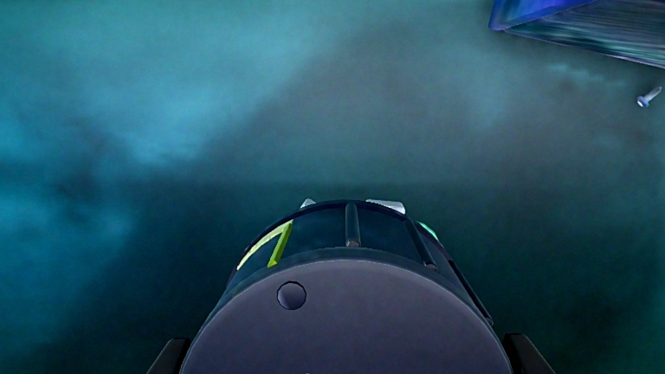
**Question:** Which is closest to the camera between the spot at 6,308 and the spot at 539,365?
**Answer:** Looking at the spot at 6,308 and the spot at 539,365, the camera sits closer to the spot at 539,365.

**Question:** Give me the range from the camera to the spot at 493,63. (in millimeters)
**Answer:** From where the picture was taken, the spot at 493,63 is about 171 millimeters away.

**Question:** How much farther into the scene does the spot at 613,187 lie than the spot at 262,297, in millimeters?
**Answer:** Behind the spot at 262,297, at a greater camera distance, sits the spot at 613,187, by 83 millimeters.

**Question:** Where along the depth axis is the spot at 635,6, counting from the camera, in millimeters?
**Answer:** Along the camera's viewing axis, the spot at 635,6 is 99 millimeters out.

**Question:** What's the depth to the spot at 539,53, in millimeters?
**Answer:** In this image, the depth of the spot at 539,53 is roughly 170 millimeters.

